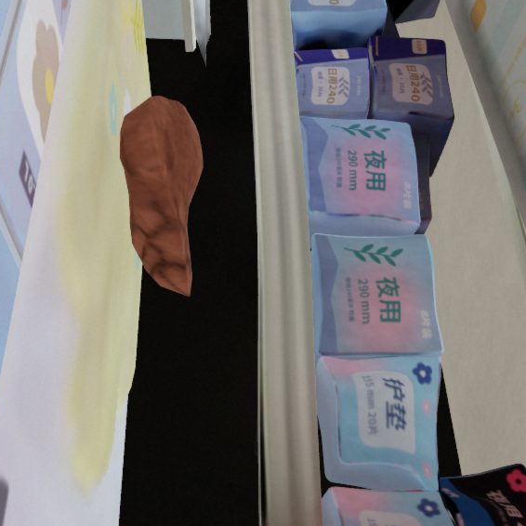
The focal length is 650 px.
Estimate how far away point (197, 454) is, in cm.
91.0
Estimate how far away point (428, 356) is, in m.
0.575
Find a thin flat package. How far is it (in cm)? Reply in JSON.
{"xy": [61, 444], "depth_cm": 17.9}
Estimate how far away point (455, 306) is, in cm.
90.0
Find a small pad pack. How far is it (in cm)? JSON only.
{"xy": [393, 414], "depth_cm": 54.1}
